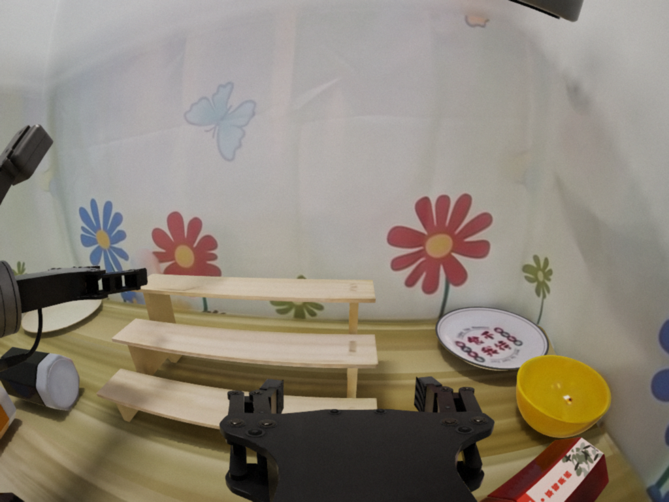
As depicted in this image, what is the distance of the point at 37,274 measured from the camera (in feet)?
0.563

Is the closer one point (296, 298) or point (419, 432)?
point (419, 432)

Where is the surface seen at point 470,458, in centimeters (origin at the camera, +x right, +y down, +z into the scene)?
(4.9, 7.5, 8.4)

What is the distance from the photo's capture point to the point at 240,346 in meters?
0.295

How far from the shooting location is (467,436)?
0.238 ft

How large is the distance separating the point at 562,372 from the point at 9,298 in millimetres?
550

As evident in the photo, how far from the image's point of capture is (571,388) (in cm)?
27.0

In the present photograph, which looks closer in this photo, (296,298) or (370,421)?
(370,421)

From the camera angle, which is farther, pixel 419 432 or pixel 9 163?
pixel 9 163

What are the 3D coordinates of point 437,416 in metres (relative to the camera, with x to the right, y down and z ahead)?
(0.036, 0.057, 0.091)

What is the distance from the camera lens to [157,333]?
12.07 inches

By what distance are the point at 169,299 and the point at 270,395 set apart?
324 mm

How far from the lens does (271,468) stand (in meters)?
0.065

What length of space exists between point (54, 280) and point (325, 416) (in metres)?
0.241

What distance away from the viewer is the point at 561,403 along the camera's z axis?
267 millimetres

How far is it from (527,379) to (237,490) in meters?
0.355

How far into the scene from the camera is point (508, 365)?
1.149ft
